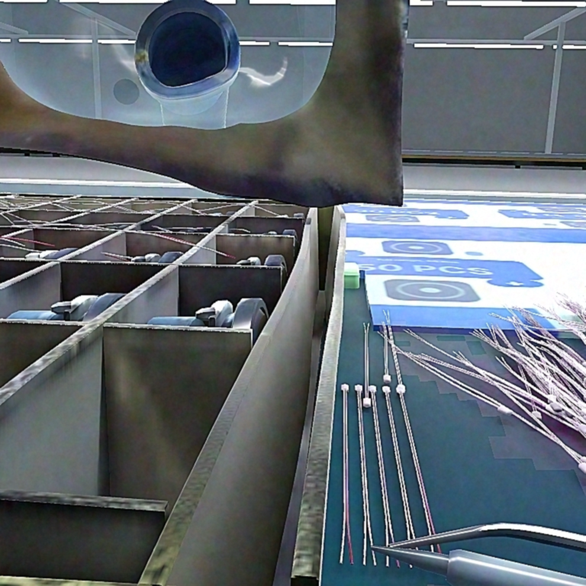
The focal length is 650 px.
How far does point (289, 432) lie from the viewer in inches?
7.47

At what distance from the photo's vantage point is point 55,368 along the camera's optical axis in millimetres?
129

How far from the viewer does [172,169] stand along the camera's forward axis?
1.031ft

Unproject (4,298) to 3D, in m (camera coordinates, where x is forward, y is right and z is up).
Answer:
(0.190, -0.084, -0.002)

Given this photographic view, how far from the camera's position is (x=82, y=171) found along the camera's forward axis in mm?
1794

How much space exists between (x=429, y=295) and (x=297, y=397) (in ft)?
0.814

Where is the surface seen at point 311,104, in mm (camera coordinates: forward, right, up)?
(338, 10, 98)

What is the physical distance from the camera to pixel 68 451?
0.137 metres

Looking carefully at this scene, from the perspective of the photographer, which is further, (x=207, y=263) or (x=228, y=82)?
(x=228, y=82)

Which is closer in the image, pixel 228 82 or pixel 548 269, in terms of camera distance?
pixel 228 82

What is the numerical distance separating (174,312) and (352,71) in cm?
18.0

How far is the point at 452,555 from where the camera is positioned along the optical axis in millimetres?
145

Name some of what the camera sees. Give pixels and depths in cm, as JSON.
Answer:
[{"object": "soldering iron", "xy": [470, 573], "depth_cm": 14.1}]

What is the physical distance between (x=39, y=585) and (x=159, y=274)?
146 millimetres

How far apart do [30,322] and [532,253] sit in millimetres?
521

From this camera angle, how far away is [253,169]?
12.96 inches

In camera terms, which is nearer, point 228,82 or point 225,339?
point 225,339

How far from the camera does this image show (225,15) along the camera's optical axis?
426mm
